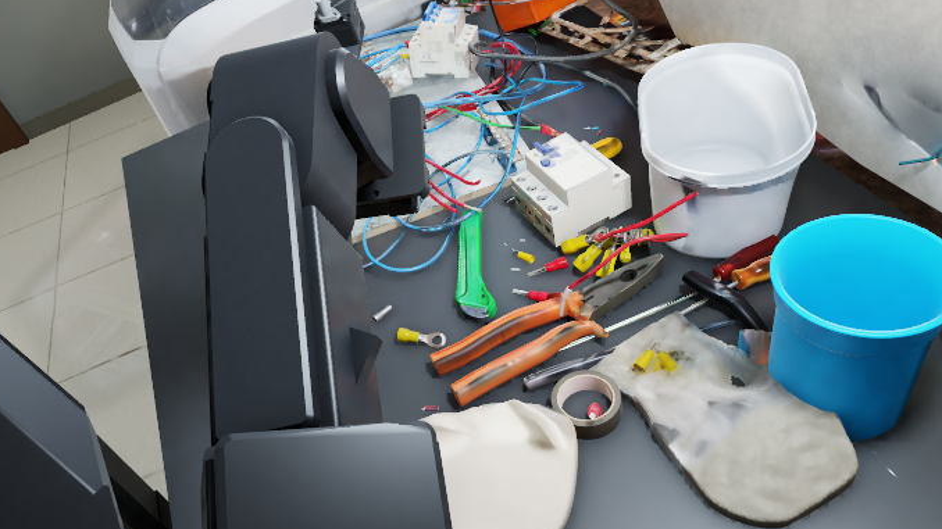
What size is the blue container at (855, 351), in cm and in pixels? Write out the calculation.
Physical size ≈ 13.1 cm
Edges: (801, 399), (899, 219)
Size in the image = √((899 − 801)² + (399 − 219)²) = 205 px
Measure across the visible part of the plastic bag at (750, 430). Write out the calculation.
Physical size ≈ 17.8 cm
Edges: (655, 322), (818, 507)
Size in the image = √((818 − 655)² + (507 − 322)²) = 247 px
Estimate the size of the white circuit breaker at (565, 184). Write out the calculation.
Physical size ≈ 10.1 cm
Edges: (531, 150), (604, 223)
Size in the image = √((604 − 531)² + (223 − 150)²) = 103 px
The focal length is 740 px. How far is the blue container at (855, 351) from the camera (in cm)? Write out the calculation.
Distance from the camera = focal length × physical size / size in the image = 740 × 13.1 / 205 = 47.3 cm
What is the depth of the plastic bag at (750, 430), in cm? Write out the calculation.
Distance from the camera = focal length × physical size / size in the image = 740 × 17.8 / 247 = 53.3 cm
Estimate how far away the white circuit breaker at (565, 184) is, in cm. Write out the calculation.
Distance from the camera = focal length × physical size / size in the image = 740 × 10.1 / 103 = 72.6 cm
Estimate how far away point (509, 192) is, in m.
0.792
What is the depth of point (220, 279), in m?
0.314
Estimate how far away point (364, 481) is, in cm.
25.6
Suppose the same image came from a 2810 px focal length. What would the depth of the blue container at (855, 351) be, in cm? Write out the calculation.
Distance from the camera = focal length × physical size / size in the image = 2810 × 13.1 / 205 = 179.6 cm
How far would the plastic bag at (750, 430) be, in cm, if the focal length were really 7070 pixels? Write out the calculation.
Distance from the camera = focal length × physical size / size in the image = 7070 × 17.8 / 247 = 509.5 cm
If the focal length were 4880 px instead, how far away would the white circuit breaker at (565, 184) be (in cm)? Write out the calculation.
Distance from the camera = focal length × physical size / size in the image = 4880 × 10.1 / 103 = 478.5 cm
